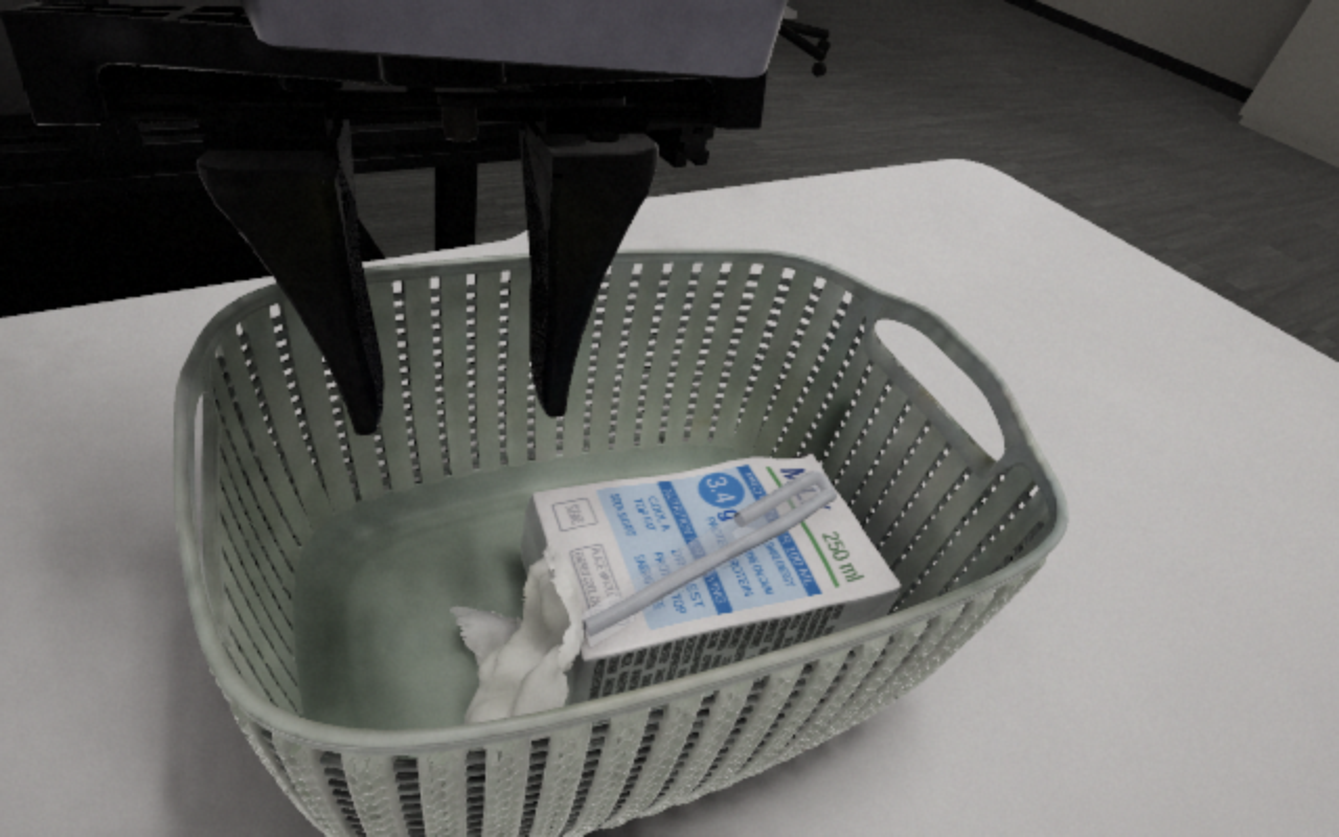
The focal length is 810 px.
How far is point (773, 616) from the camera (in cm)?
23.6
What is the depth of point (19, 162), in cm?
44.4
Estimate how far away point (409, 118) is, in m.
0.172
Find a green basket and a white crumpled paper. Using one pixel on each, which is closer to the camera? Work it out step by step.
Green basket: pixel (342, 651), depth ≈ 24.4 cm
White crumpled paper: pixel (532, 674), depth ≈ 20.2 cm
Comparison: 20.2 < 24.4
Closer to the camera: white crumpled paper
